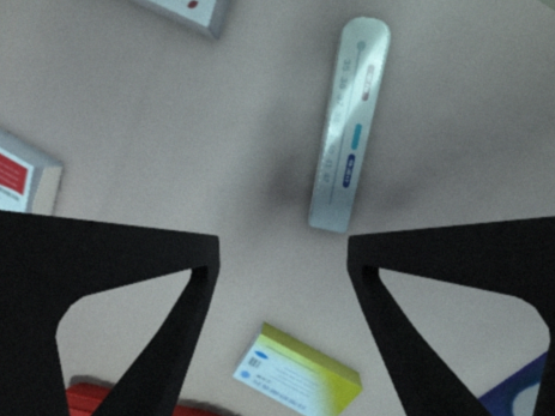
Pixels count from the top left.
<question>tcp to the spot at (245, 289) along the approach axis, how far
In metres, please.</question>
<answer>0.100 m</answer>
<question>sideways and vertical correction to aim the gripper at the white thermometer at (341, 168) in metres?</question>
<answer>Right 0.043 m and up 0.032 m</answer>
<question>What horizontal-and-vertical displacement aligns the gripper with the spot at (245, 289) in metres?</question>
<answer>Left 0.032 m and down 0.080 m</answer>
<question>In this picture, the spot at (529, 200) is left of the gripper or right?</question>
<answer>Right</answer>
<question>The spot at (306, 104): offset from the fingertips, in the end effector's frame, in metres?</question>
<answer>Right 0.019 m, up 0.077 m and forward 0.079 m</answer>
